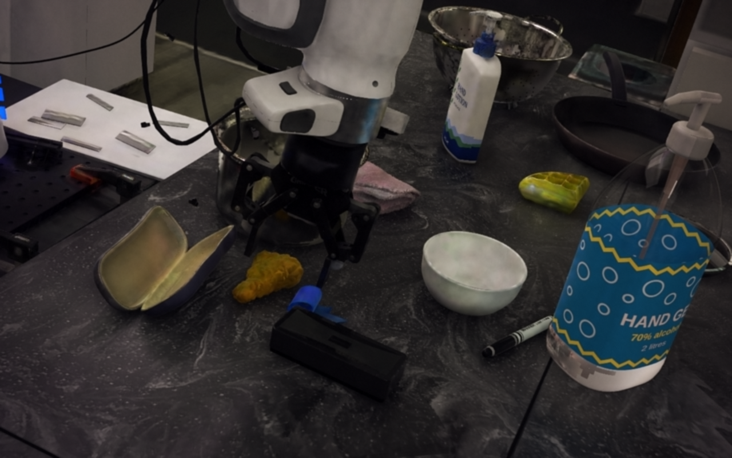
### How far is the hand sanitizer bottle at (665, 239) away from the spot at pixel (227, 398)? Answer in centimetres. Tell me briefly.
Around 40.9 centimeters, point to point.

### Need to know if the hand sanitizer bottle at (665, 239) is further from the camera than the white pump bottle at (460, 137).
no

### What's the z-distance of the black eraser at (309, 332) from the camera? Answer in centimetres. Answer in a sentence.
I'd say 84.7 centimeters.

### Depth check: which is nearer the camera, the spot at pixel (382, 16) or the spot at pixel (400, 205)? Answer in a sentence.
The spot at pixel (382, 16) is nearer the lens.

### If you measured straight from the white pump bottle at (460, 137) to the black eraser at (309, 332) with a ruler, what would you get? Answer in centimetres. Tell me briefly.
Around 53.5 centimeters.

